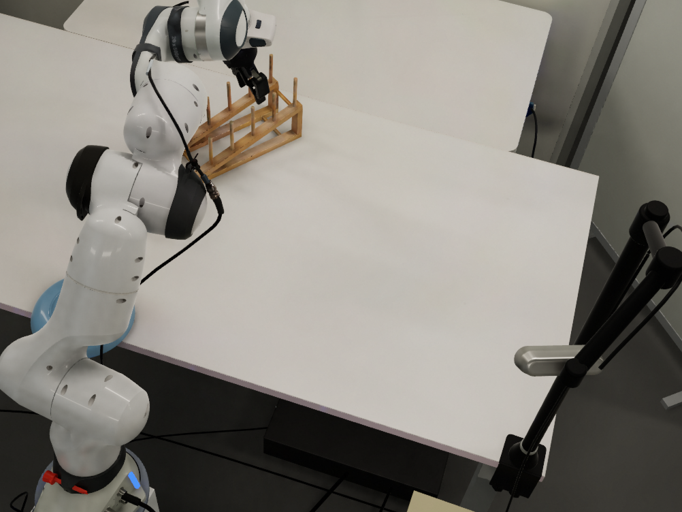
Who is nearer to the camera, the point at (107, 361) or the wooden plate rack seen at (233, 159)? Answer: wooden plate rack seen at (233, 159)
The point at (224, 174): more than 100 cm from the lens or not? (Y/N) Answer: Y
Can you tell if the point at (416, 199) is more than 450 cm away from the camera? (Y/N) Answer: N
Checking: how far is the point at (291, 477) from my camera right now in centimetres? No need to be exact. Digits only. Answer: 236
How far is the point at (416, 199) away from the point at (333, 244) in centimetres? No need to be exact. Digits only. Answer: 23
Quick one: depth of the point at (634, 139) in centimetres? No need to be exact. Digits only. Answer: 257
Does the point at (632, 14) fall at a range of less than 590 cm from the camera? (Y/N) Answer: Y
